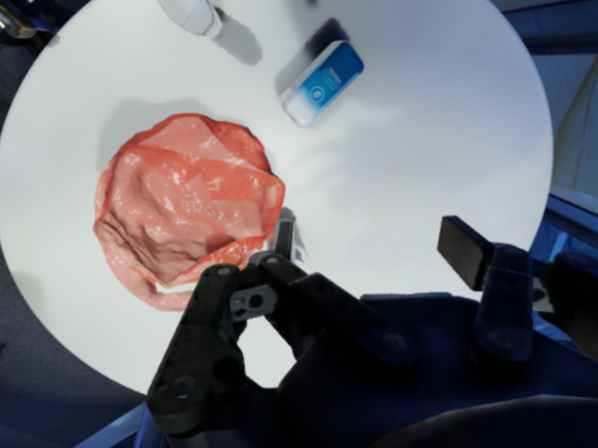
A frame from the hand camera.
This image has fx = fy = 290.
Question: I want the one farther from the camera, the small container @ <299, 99> or the red plastic bag @ <185, 202>.
Answer: red plastic bag

Question: What's the distance from my viewpoint to the spot at <371, 369> (inches)? Digits only.
Answer: 2.8

Question: distance from camera to the spot at <80, 268> (inches)? Digits only.
Answer: 17.7

Question: I need the actual distance from the red plastic bag @ <185, 202> to the spot at <457, 357>, not the on-screen one. Use inches. Digits only.
Answer: 15.9

Question: The spot at <80, 268> to the small container @ <299, 99>, how far (inches)? Digits only.
Answer: 16.3

Question: What's the camera-distance offset of the spot at <380, 94> beyond the spot at <173, 364> (inches)? Digits only.
Answer: 12.4

Question: please estimate depth for the spot at <457, 357>
Use inches. Digits only.
Answer: 2.9

